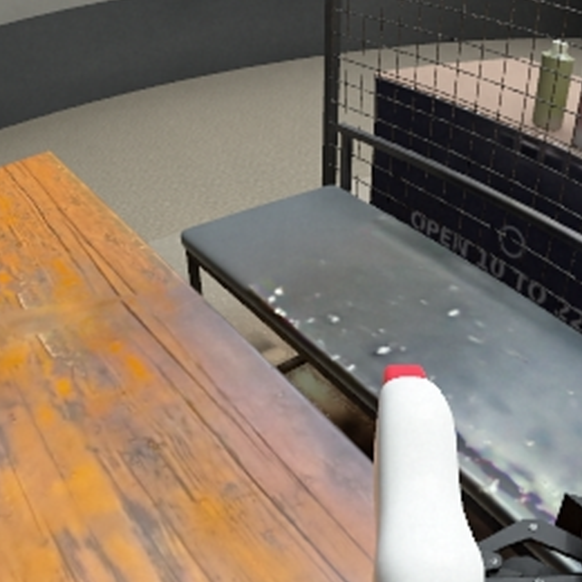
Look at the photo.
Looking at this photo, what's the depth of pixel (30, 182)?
39.4 inches.
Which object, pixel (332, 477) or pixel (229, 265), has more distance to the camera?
Pixel (229, 265).
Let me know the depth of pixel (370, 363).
38.0 inches.
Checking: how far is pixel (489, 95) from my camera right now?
51.9 inches.
